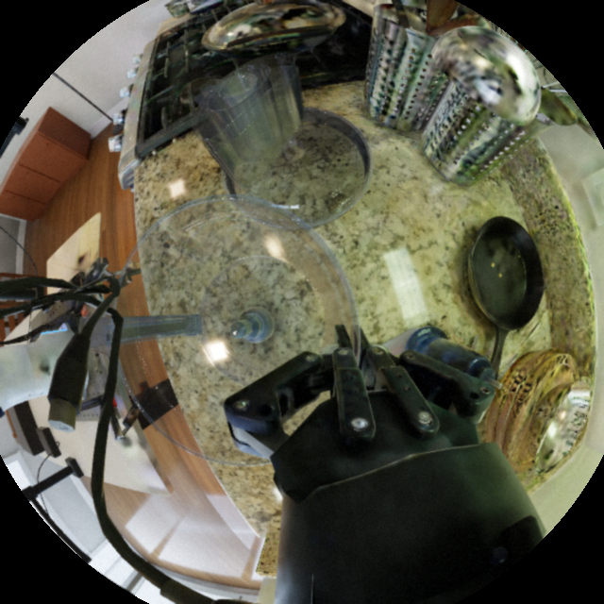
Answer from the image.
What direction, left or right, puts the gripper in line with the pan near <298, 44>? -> I'd say left.
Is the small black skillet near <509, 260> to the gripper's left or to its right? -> Easy: right.
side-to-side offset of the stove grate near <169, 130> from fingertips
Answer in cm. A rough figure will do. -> Something like 27cm left.
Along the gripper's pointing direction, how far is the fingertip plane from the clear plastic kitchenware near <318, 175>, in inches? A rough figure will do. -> The clear plastic kitchenware near <318, 175>: 5in.
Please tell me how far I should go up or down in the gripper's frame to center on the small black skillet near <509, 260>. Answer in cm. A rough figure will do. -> It's 6cm up.
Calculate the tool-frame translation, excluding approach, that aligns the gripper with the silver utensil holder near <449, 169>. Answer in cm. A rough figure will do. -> It's 17cm right and 17cm up.
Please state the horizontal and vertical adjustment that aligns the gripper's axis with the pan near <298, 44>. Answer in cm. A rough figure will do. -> Move the gripper 4cm left and 40cm up.
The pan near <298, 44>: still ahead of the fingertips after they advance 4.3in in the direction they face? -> Yes.
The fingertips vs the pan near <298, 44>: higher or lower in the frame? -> The fingertips are lower in the frame.
